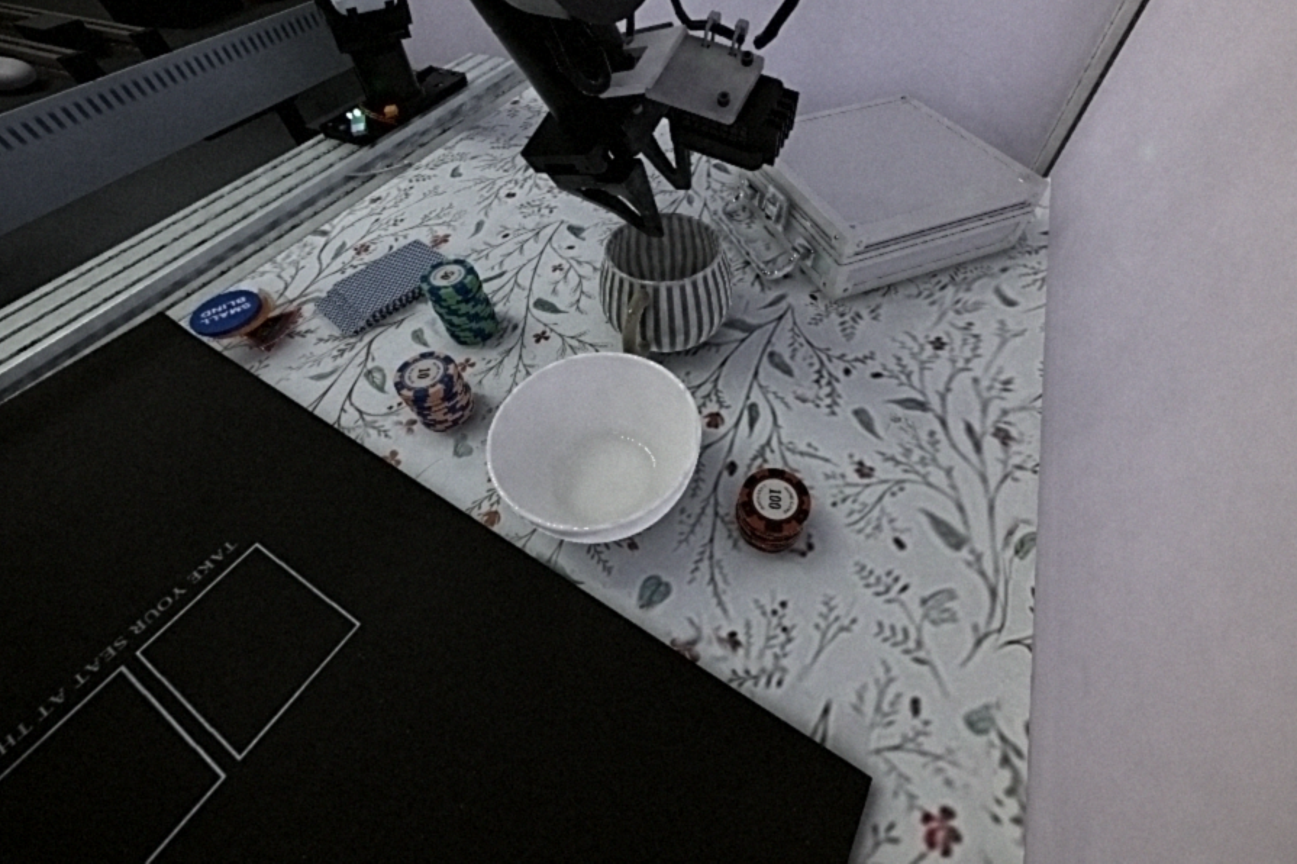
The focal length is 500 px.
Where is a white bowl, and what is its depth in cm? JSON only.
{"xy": [619, 471], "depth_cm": 33.1}
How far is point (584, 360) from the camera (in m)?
0.322
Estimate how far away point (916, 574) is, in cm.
29.0
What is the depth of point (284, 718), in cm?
25.1
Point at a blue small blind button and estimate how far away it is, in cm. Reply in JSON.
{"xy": [222, 322], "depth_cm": 38.8}
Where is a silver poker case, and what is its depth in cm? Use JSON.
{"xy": [852, 212], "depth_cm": 40.4}
